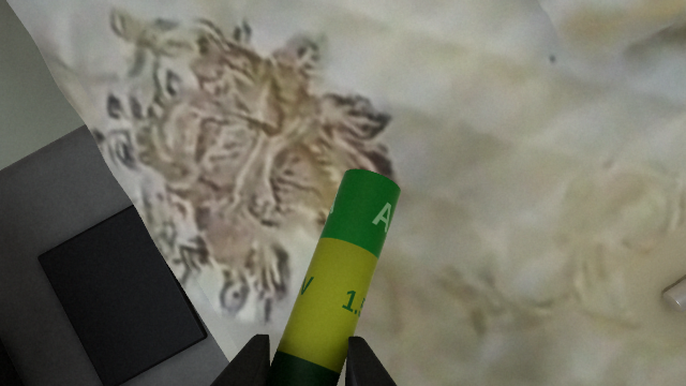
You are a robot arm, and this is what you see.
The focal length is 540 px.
Depth check: is the green-yellow battery seen at (322, 335) in front of the spot at (176, 163) from the camera's point of view?
yes
what's the real distance the green-yellow battery seen at (322, 335) to the spot at (332, 314)
(in mm) Tell me briefly.
The distance from the green-yellow battery seen at (322, 335) to the spot at (332, 314) is 4 mm.
How much distance separates the camera from the spot at (657, 203) (mm)? Tell me briefly.
From where the picture was taken, the spot at (657, 203) is about 206 mm away.
Where along the depth axis is the spot at (332, 314), counting from the camera (mm)? Tell me briefly.
The range from the camera to the spot at (332, 314) is 106 mm.
What depth does the camera see the spot at (664, 300) at (mm)? Tell me briefly.
Seen from the camera, the spot at (664, 300) lies at a depth of 205 mm.
